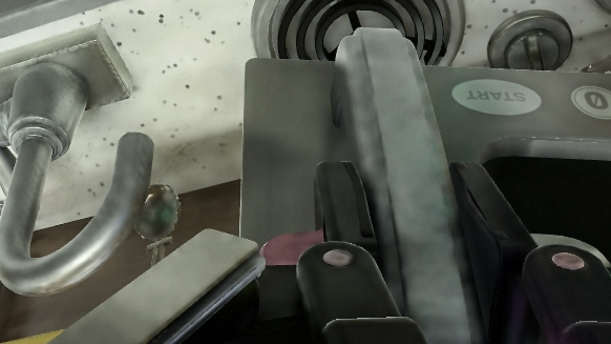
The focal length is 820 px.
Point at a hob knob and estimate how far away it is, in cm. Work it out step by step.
Location: (533, 52)
Endpoints: (505, 49), (560, 49)
Apparent size = 560 - 505 = 55 px
Actual size ≈ 3.4 cm
Depth = focal length * actual size / apparent size = 820 * 3.4 / 55 = 50.7 cm
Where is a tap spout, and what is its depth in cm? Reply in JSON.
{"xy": [21, 270], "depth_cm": 40.0}
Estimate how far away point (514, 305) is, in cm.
12.9
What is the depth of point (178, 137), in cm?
58.7
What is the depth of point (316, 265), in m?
0.120
